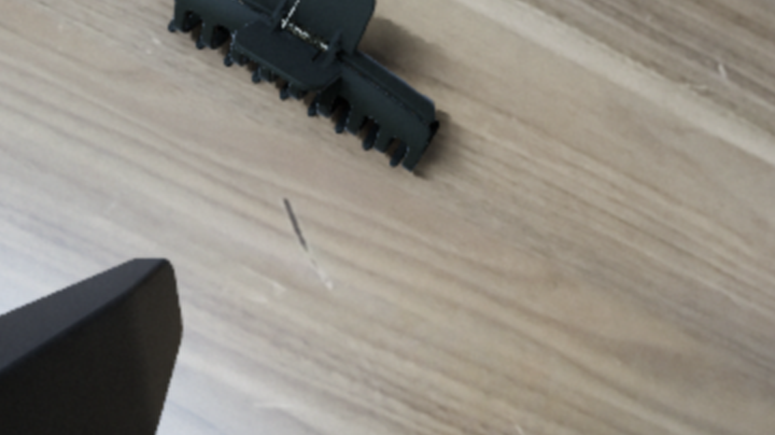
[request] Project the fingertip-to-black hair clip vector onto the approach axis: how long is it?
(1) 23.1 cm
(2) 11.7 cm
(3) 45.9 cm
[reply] 1
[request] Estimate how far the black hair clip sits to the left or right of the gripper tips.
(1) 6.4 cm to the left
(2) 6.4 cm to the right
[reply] 1
